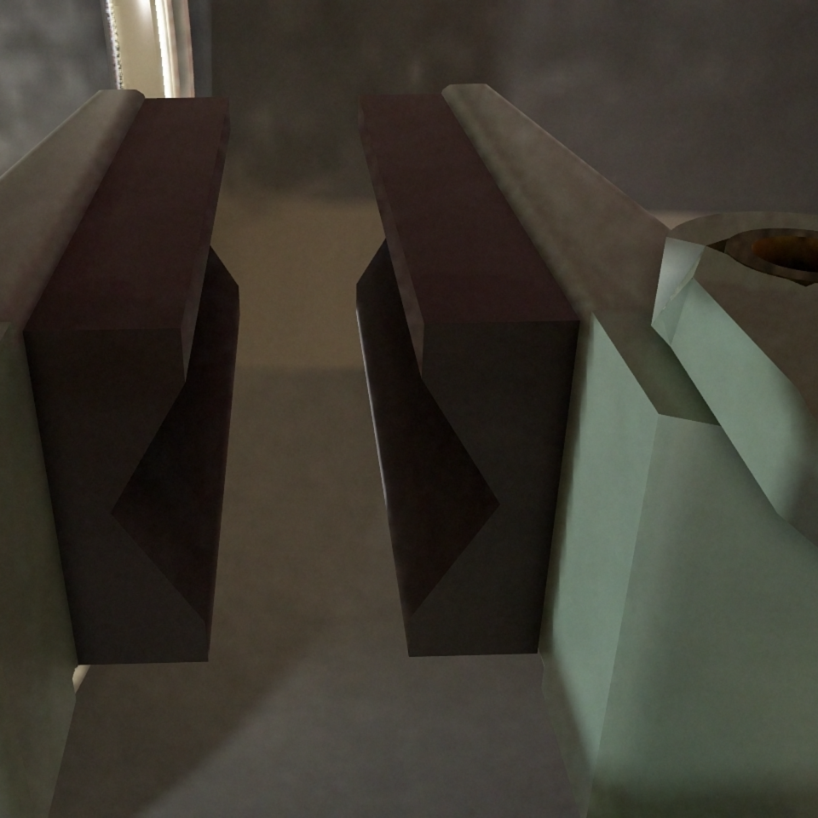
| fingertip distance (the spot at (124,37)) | 10.3 centimeters |
